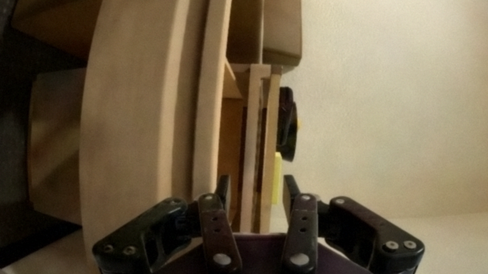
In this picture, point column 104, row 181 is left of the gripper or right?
Left

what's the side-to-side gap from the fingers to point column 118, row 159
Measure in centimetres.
12 centimetres to the left

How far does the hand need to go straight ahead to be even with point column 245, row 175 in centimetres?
~28 centimetres

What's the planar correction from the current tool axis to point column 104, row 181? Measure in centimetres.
14 centimetres to the left and 1 centimetre down

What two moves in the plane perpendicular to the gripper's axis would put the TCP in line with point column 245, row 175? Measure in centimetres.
2 centimetres to the left and 10 centimetres down

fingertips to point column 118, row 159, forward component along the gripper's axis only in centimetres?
~3 centimetres

